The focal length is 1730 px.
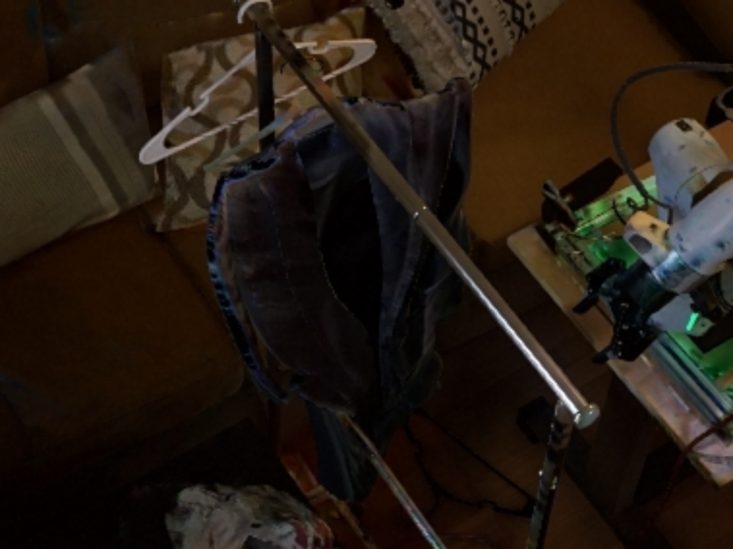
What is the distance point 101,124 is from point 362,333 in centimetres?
97.3

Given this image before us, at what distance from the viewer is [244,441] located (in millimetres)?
3301

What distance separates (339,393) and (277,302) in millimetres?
289

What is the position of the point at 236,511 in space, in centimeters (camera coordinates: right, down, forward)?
(-23.4, 42.8, 313.3)

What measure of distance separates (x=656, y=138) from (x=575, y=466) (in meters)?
1.049

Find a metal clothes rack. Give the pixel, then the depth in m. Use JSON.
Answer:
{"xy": [571, 410], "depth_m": 1.988}

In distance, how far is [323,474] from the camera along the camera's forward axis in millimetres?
3187

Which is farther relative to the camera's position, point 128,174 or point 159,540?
point 128,174

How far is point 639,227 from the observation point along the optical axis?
240.8cm

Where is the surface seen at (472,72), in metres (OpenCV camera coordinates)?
(0.226, -0.429, 3.681)

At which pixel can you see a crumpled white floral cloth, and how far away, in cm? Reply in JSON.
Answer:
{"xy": [234, 520], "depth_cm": 312.2}

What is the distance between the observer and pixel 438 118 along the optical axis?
241.9 cm

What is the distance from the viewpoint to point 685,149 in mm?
2808

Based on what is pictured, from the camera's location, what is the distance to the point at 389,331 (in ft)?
8.931

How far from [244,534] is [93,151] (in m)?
0.856

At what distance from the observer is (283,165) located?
7.790ft

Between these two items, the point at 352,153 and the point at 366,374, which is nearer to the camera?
the point at 352,153

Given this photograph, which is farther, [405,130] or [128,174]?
[128,174]

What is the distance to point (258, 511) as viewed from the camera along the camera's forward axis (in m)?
3.148
